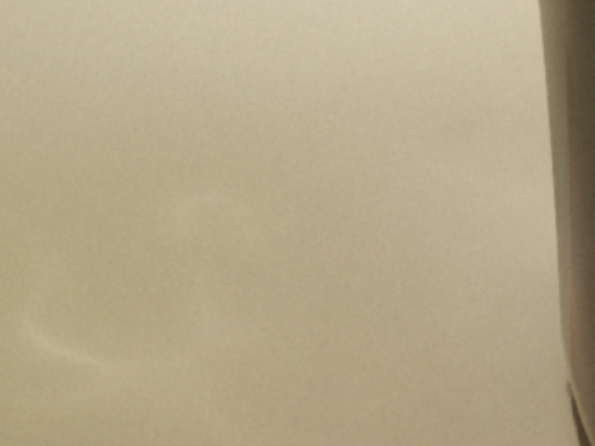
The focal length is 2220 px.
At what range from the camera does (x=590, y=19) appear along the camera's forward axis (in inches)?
27.93

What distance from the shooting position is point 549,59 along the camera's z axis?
79.9cm

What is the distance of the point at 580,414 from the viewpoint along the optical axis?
0.849 m

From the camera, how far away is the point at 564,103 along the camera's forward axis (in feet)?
2.533

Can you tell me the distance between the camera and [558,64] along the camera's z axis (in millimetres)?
774
